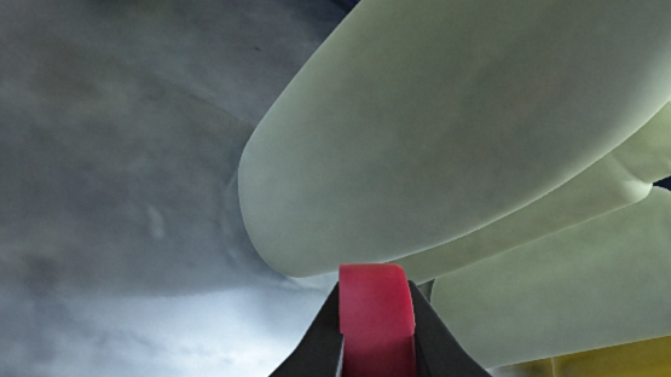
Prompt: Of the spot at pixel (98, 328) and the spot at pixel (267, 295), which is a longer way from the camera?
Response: The spot at pixel (267, 295)

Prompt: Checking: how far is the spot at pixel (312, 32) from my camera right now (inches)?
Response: Approximately 11.8 inches

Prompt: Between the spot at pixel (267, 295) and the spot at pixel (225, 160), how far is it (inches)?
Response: Approximately 2.6 inches

